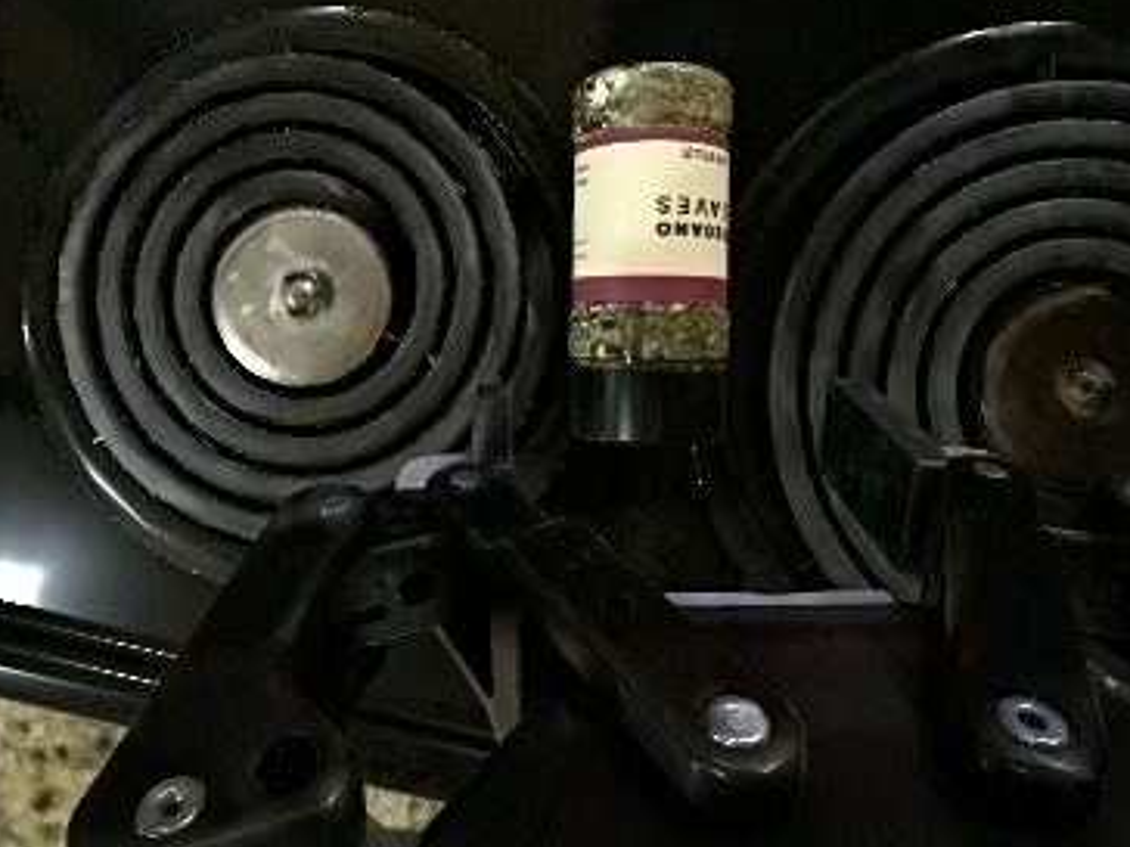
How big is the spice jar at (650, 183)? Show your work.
Physical size ≈ 8.1 cm
Opposite edges: (648, 371), (652, 62)
Apparent size = √((652 - 648)² + (371 - 62)²) = 309 px
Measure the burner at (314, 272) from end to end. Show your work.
Physical size ≈ 14.4 cm
Opposite edges: (71, 375), (514, 188)
Apparent size = √((514 - 71)² + (375 - 188)²) = 481 px
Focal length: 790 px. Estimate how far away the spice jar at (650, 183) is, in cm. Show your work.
Distance from the camera = focal length · physical size / apparent size = 790 · 8.1 / 309 = 20.7 cm
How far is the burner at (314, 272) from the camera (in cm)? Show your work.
Distance from the camera = focal length · physical size / apparent size = 790 · 14.4 / 481 = 23.7 cm
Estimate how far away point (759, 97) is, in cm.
25.0
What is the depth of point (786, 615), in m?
0.09
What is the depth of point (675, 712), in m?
0.07
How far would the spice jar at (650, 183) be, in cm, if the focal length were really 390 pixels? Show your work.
Distance from the camera = focal length · physical size / apparent size = 390 · 8.1 / 309 = 10.2 cm
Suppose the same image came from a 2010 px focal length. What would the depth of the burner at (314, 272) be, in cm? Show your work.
Distance from the camera = focal length · physical size / apparent size = 2010 · 14.4 / 481 = 60.2 cm
